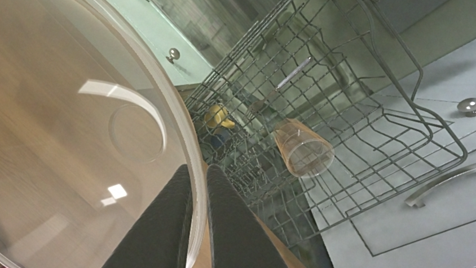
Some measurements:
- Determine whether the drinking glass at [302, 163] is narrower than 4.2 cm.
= no
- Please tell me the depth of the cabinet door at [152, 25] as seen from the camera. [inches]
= 24.5
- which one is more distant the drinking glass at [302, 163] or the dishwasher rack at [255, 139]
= dishwasher rack
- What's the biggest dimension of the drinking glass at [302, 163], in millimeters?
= 144
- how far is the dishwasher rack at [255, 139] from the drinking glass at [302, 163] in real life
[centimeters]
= 13.1
